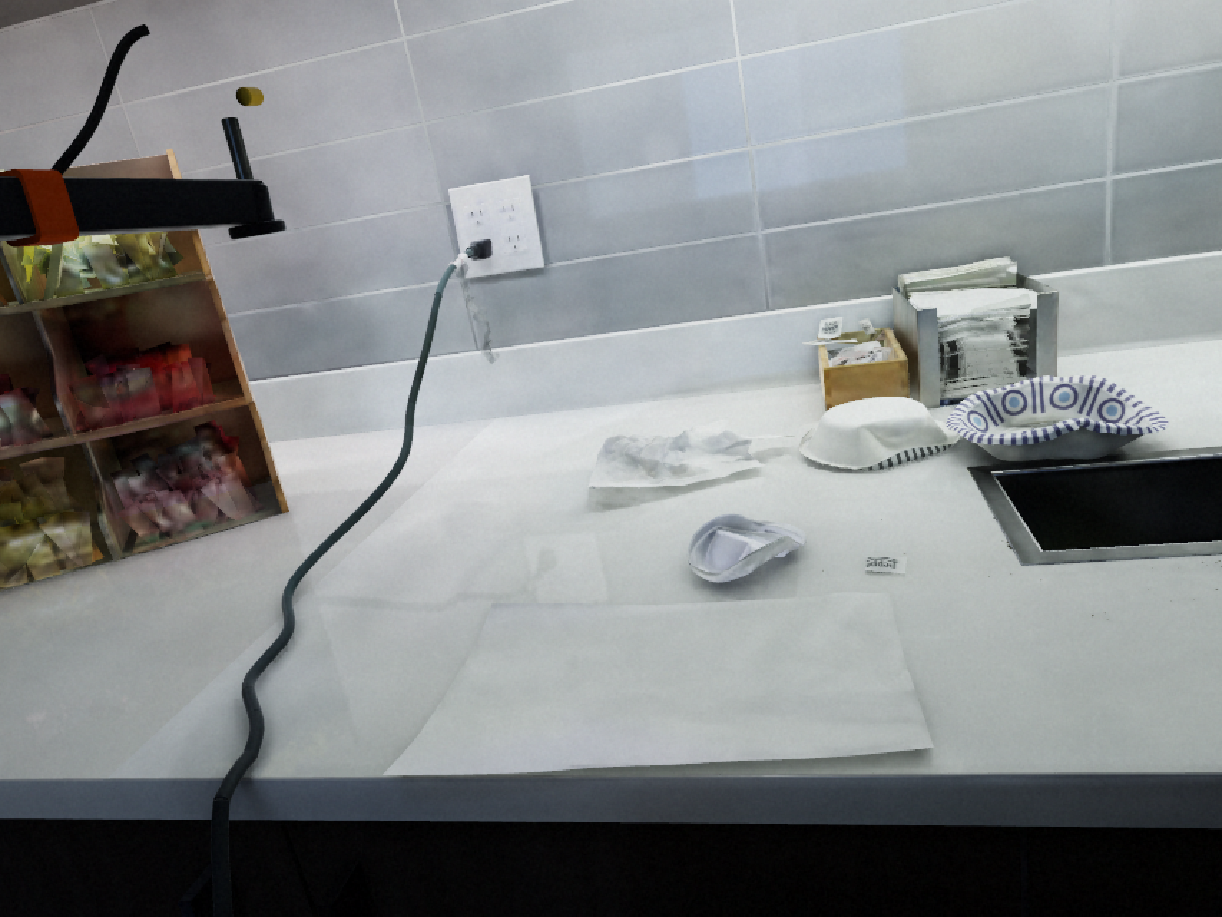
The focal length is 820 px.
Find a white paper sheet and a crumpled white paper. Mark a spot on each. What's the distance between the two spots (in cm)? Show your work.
White paper sheet: at (515, 708), depth ~ 49.7 cm
Crumpled white paper: at (635, 457), depth ~ 86.0 cm
Difference in the image plane ~ 17.3 cm
Depth difference = 86.0 - 49.7 = 36.3 cm
Straight-line distance = sqrt(difference in the image plane**2 + depth difference**2) = sqrt(17.3**2 + 36.3**2) = 40.2 cm
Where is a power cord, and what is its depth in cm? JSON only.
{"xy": [271, 654], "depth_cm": 60.4}
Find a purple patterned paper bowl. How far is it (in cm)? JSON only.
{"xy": [1121, 420], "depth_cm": 73.2}
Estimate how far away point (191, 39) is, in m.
1.101
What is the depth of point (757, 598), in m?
0.578
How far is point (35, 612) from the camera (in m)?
0.777
